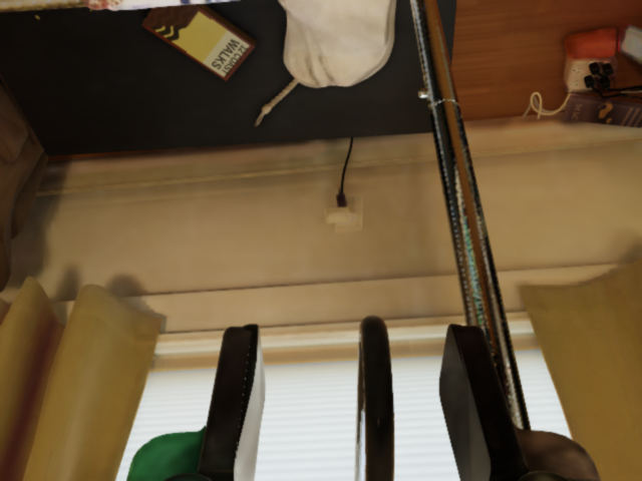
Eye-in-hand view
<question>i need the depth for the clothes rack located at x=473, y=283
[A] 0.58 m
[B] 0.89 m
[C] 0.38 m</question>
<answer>C</answer>
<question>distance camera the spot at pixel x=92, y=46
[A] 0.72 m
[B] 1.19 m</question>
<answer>B</answer>
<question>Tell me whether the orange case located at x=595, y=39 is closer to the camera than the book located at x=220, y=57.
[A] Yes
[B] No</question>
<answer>B</answer>
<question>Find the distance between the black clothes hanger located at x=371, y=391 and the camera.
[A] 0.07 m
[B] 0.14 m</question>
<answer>B</answer>
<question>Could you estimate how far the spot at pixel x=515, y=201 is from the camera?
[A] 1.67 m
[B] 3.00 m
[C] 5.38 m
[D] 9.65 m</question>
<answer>A</answer>
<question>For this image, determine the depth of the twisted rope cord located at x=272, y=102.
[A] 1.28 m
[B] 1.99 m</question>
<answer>A</answer>
